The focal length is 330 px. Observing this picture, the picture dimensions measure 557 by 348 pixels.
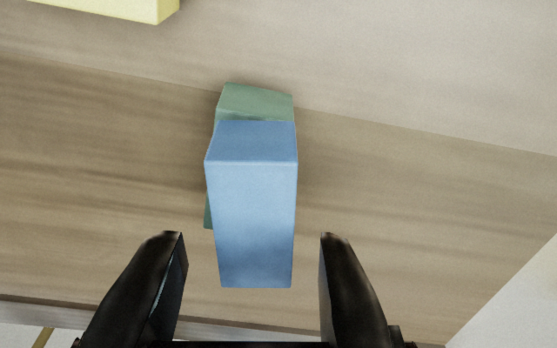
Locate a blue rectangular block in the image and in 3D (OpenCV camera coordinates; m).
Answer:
(240, 175), at (-0.011, 0.000, 0.101)

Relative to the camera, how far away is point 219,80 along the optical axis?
141 millimetres

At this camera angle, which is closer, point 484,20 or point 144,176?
point 484,20

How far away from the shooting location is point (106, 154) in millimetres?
163

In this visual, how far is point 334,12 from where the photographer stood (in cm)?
12.5

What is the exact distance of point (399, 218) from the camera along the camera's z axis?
0.612 feet

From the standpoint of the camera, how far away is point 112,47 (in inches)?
5.23

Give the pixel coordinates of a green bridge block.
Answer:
[273,105]

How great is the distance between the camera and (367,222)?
188 mm

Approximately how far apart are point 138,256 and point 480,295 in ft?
0.74

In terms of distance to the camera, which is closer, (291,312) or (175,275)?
(175,275)

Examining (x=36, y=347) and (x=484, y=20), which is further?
(x=36, y=347)

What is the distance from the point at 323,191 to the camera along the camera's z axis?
0.18 m

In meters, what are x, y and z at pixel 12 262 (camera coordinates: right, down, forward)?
(-0.168, 0.056, 0.210)

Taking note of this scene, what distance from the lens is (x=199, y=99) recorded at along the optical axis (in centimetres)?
14.6

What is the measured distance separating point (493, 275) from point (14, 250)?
0.30 meters

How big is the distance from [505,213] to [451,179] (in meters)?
0.04

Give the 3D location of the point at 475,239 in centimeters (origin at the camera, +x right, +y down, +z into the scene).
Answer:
(11.7, 3.9, 19.6)

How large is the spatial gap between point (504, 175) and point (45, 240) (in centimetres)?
25.9
